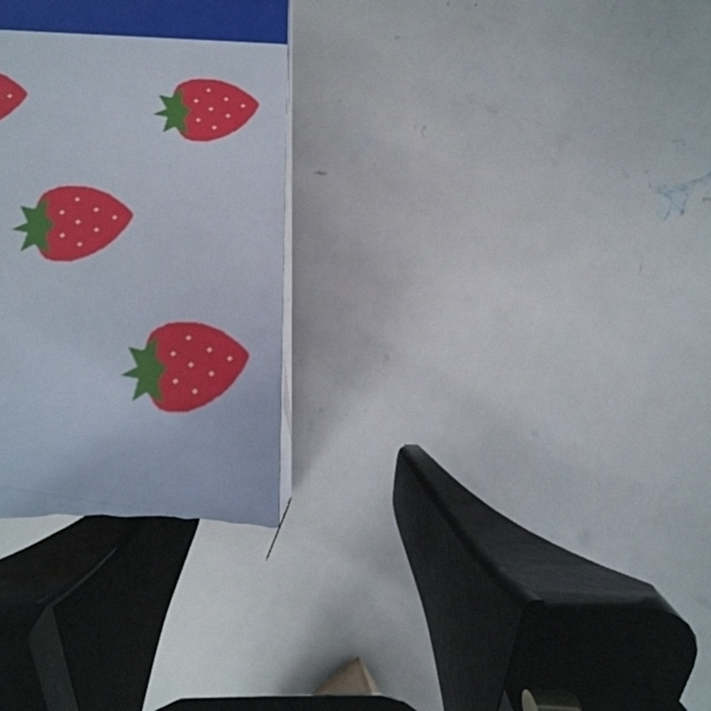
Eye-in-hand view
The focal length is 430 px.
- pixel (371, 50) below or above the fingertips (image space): above
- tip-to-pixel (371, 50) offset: right 45 millimetres, up 161 millimetres, forward 208 millimetres
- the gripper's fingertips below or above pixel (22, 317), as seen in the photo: below
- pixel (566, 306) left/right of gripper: right
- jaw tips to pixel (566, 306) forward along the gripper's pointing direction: 112 millimetres
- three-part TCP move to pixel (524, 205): right 126 millimetres, up 71 millimetres, forward 147 millimetres
